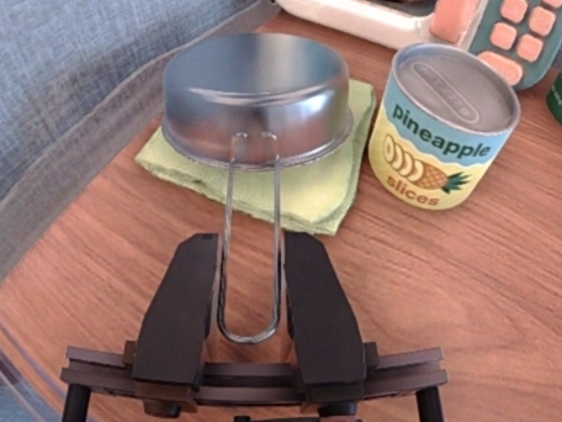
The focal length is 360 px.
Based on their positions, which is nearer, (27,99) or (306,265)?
(306,265)

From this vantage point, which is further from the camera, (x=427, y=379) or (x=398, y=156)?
(x=398, y=156)

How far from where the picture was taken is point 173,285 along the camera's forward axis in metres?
0.089

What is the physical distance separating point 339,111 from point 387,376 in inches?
4.20

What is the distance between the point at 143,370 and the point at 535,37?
0.275 m

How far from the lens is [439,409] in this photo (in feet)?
0.252

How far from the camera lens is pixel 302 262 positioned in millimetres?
97

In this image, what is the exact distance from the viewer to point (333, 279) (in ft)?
0.304

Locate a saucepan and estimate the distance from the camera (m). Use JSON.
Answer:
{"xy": [217, 109], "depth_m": 0.128}

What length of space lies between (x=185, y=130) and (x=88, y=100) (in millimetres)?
69

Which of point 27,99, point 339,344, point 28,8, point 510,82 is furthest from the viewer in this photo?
point 510,82

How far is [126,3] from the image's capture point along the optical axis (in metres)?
0.151

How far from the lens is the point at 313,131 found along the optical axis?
0.463 ft

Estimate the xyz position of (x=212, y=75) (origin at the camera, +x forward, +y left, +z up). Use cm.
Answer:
(13.9, 2.8, 5.6)

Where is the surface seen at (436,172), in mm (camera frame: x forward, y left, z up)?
(148, -69, 16)

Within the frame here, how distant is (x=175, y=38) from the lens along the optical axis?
0.201m

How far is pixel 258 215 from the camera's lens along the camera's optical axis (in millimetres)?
162

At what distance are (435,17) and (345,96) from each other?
0.375 feet
